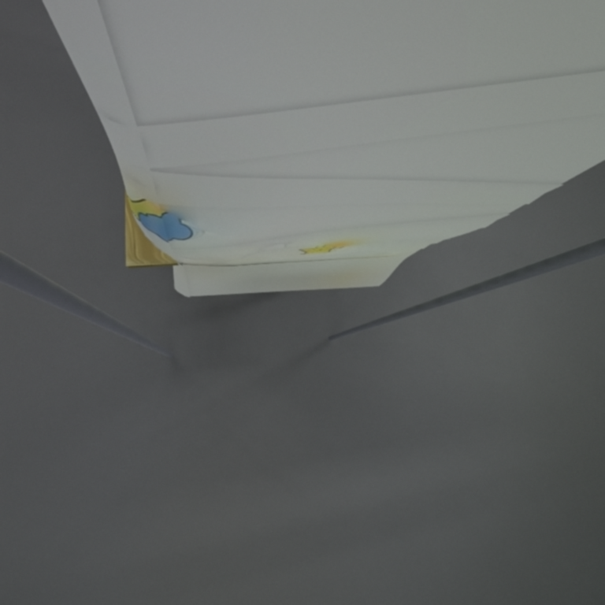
Let me know the depth of the white panel located at x=114, y=96. Measure in cm.
=> It's about 26.3 centimeters away.
what depth is pixel x=206, y=203 at
Measure in cm.
=> About 41.5 centimeters from the camera.
What is the depth value of pixel x=45, y=138 in cm?
=> Maybe 141.6 centimeters.
depth of pixel x=98, y=169
Measure in cm.
=> It's 144.3 centimeters away.
Taking 90 centimeters as the threshold, is pixel x=443, y=383 beyond it from the camera? Write 1 for yes and 0 for no.
=> 1
How far from the camera would you say pixel x=501, y=77 is in cm?
=> About 28.8 centimeters from the camera.
Which is further off, pixel x=275, y=437 or pixel x=461, y=169?
=> Pixel x=275, y=437 is the farther one.
